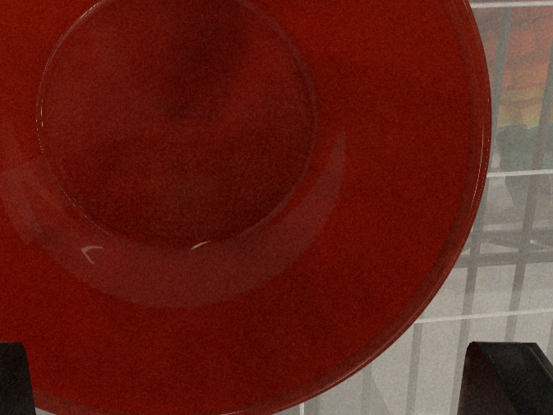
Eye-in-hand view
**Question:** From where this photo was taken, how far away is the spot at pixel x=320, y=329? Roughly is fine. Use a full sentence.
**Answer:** The camera sees the spot at pixel x=320, y=329 at a depth of 19 centimetres.

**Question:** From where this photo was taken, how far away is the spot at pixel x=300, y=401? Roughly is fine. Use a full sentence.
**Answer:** The camera sees the spot at pixel x=300, y=401 at a depth of 18 centimetres.

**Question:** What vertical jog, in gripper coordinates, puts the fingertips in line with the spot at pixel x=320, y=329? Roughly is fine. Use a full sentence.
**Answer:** For the arm to point straight at the spot at pixel x=320, y=329, its up/down shift in the tool frame is 5 centimetres down.

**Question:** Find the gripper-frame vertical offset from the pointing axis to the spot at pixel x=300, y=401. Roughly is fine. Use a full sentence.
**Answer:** In the gripper's frame, the vertical correction needed to align with the spot at pixel x=300, y=401 is 7 centimetres down.

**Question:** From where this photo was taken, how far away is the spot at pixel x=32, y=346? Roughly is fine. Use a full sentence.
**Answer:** The camera sees the spot at pixel x=32, y=346 at a depth of 18 centimetres.

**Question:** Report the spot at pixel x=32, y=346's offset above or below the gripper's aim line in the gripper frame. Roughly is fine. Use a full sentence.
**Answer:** In the gripper's frame, the vertical correction needed to align with the spot at pixel x=32, y=346 is 5 centimetres down.

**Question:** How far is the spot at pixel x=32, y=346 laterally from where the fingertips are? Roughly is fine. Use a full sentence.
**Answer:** The side-to-side move that centers the gripper on the spot at pixel x=32, y=346 is 6 centimetres to the left.

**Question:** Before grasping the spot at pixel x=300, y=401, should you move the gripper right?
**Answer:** yes

